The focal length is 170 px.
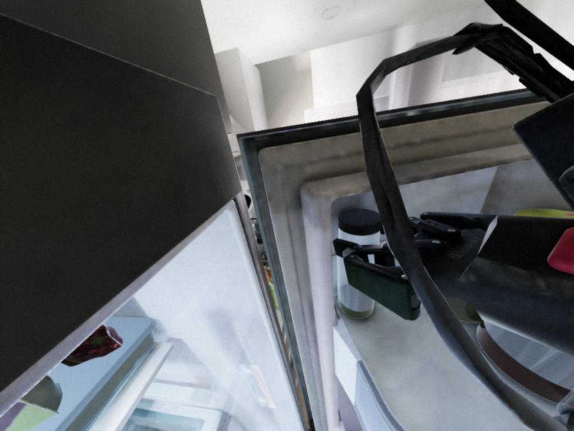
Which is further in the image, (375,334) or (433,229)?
(375,334)

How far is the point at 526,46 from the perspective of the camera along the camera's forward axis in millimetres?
72

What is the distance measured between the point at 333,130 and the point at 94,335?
1.342 ft

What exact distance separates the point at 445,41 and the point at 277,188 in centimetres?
11.6

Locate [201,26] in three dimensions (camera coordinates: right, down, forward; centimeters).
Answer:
(-8.1, -17.8, 15.7)

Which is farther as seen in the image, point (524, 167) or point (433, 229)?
point (524, 167)

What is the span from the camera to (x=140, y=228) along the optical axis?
0.09m

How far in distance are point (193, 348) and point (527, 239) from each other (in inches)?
18.41

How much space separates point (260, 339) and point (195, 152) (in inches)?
12.04

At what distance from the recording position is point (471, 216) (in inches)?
6.31

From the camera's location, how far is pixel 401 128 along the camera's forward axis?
0.14 m

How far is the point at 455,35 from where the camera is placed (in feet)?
0.23

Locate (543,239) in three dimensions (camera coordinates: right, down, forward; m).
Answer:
(0.130, 0.012, 0.085)

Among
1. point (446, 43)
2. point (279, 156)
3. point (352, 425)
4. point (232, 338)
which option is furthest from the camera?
point (352, 425)

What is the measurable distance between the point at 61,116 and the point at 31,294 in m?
0.06

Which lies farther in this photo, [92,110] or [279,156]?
[279,156]

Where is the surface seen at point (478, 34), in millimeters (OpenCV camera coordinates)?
(80, -75, 69)

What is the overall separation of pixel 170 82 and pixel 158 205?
8.4cm

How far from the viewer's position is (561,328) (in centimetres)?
7.7

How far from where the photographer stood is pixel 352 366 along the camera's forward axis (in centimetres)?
14.8

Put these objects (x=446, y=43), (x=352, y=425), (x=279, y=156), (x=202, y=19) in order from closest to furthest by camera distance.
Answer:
(x=446, y=43)
(x=279, y=156)
(x=202, y=19)
(x=352, y=425)

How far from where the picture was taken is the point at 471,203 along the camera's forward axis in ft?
0.92

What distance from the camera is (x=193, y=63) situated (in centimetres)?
14.2
